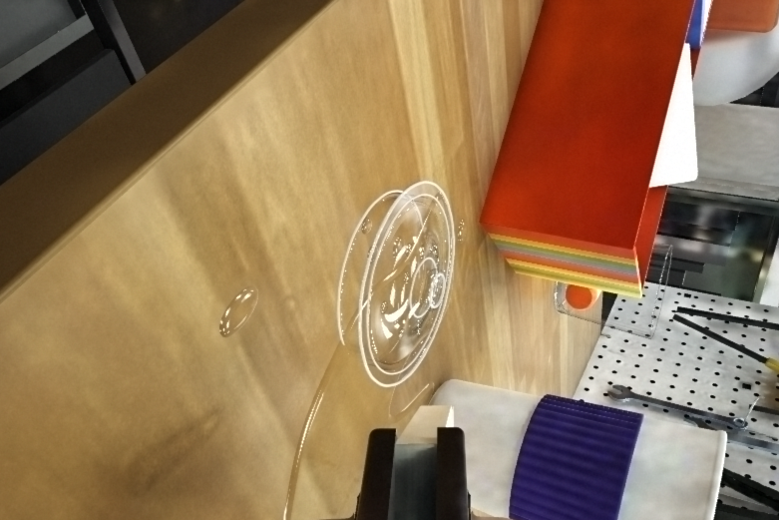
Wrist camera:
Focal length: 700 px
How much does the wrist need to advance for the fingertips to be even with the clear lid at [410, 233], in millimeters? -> The approach-axis offset between the TCP and the clear lid at [410, 233] is 148 millimeters.
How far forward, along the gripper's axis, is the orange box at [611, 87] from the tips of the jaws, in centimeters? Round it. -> The fingertips would draw even with the orange box at [611, 87] after a forward move of 30 centimeters.
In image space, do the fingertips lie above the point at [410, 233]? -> No.
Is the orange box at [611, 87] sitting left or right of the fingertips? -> In this image, the orange box at [611, 87] sits on the gripper's right.
